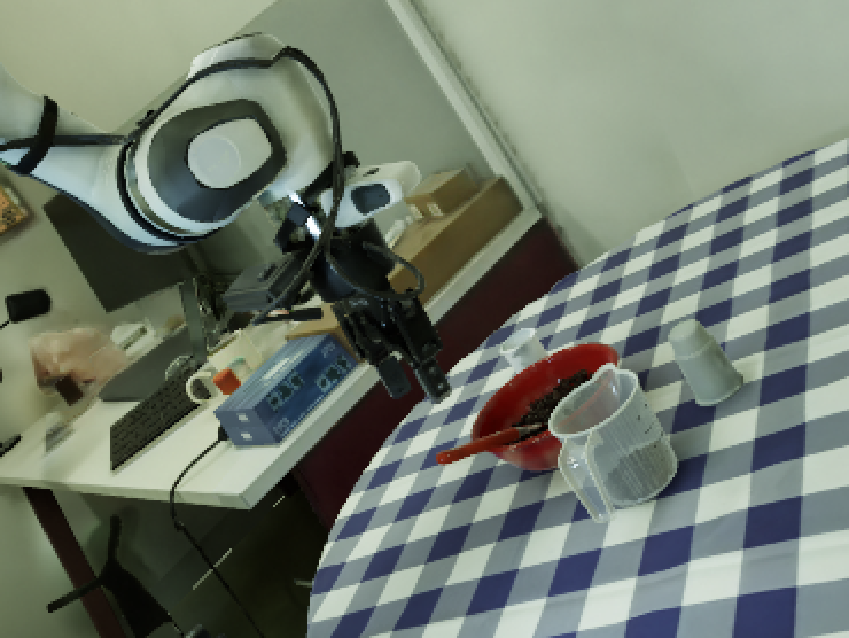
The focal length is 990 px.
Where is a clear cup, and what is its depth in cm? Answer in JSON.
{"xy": [627, 444], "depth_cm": 77.8}
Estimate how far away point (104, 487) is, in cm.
191.5
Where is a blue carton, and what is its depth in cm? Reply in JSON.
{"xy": [246, 409], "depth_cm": 150.5}
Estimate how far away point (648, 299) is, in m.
1.14
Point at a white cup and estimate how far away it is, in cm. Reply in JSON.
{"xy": [705, 356], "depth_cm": 84.8}
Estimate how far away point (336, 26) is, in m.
1.84
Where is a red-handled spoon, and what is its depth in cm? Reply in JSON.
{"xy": [515, 432], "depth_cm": 93.1}
